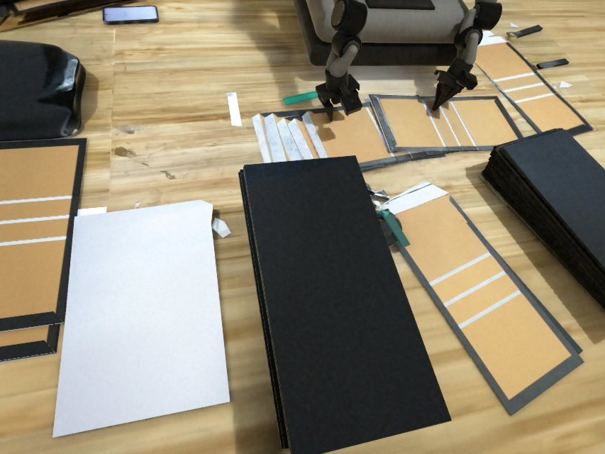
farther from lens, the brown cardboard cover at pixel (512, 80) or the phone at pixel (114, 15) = The brown cardboard cover.
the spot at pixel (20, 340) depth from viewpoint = 561 mm.
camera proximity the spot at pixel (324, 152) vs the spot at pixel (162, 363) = The spot at pixel (162, 363).
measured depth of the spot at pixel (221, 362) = 599 mm.
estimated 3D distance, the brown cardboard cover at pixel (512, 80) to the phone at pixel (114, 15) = 1375 mm.
